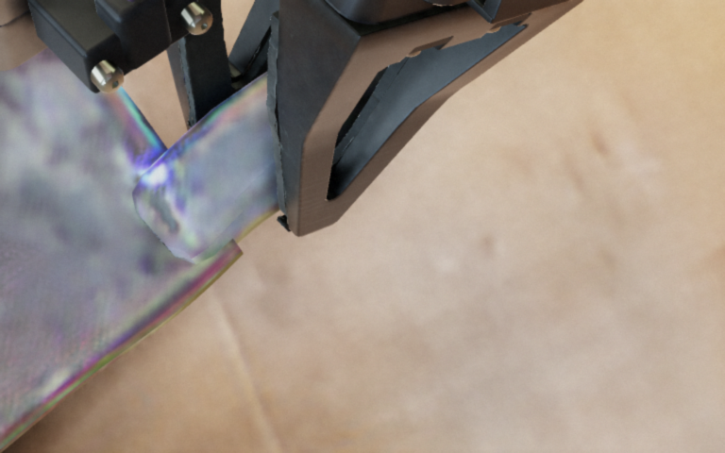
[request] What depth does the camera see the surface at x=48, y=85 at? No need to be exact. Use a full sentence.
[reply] The scene depth at the surface at x=48, y=85 is 54 centimetres.
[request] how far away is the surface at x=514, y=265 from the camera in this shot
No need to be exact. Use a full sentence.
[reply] The range from the camera to the surface at x=514, y=265 is 56 centimetres.
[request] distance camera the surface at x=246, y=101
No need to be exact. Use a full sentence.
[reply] Along the camera's viewing axis, the surface at x=246, y=101 is 52 centimetres out.
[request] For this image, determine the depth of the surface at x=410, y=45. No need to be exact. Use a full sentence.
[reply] Measured from the camera, the surface at x=410, y=45 is 46 centimetres away.
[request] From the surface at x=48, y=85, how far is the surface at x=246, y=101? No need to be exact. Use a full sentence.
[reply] The surface at x=48, y=85 and the surface at x=246, y=101 are 5 centimetres apart.
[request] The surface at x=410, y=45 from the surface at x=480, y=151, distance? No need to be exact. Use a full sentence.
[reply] The distance of the surface at x=410, y=45 from the surface at x=480, y=151 is about 11 centimetres.
